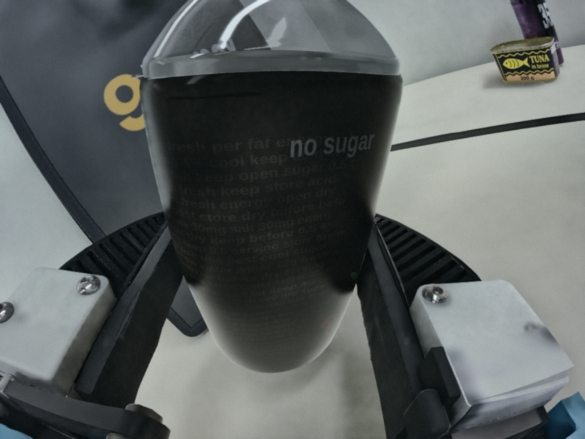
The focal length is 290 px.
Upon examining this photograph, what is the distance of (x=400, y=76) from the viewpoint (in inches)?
2.35

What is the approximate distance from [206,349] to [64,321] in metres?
0.202

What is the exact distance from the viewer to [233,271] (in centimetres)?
7.1

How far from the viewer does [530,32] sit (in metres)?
0.245

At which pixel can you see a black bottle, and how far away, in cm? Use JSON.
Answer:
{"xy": [276, 147], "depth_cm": 5.4}

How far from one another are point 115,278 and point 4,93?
20.9 centimetres

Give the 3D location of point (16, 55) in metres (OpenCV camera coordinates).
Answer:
(-0.222, -0.131, 0.128)

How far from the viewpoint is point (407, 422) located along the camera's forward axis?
0.044m

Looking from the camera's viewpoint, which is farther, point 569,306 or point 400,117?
point 400,117

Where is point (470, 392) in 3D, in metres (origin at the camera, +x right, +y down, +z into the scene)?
(0.031, 0.030, 0.037)

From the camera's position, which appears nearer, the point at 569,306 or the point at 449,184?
the point at 569,306

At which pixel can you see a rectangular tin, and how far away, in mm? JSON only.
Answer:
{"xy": [511, 58], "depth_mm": 266}

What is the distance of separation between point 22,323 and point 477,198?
0.255 meters

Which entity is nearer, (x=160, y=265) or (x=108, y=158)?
(x=160, y=265)

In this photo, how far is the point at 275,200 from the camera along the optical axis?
0.061 meters

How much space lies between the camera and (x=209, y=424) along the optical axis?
0.157 metres

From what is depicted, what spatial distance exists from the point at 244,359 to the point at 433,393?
0.265ft

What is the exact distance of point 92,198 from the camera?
186 millimetres

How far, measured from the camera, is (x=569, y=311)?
0.291ft
